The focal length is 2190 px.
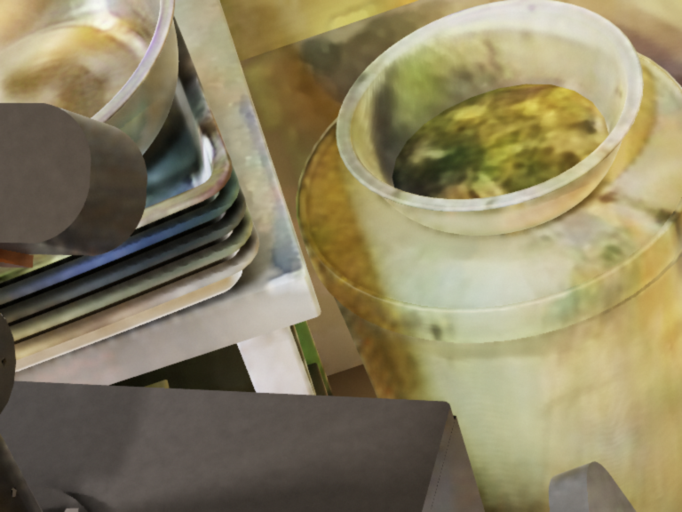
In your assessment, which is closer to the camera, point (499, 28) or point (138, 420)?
point (138, 420)

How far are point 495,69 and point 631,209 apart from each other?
0.208 m

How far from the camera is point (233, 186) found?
141.1 centimetres

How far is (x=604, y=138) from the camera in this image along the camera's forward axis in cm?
194.9

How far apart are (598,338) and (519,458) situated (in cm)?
16.6

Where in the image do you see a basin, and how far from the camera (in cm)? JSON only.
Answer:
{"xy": [572, 36], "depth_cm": 197.8}

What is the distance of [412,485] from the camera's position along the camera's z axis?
76.0cm

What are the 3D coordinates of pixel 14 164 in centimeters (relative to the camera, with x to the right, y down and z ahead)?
(-9.8, -2.7, 66.0)

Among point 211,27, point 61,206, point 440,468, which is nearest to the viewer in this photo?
point 61,206

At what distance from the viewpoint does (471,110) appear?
201.4 cm

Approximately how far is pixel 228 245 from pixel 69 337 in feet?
0.393

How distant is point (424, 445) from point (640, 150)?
4.010ft

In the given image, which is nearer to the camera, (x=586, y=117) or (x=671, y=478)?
(x=586, y=117)

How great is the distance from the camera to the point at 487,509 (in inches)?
82.44

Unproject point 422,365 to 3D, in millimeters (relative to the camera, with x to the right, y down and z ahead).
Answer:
(72, 98, 1949)

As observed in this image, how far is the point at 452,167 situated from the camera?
77.36 inches

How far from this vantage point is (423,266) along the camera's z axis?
75.74 inches

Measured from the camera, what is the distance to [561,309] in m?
1.860
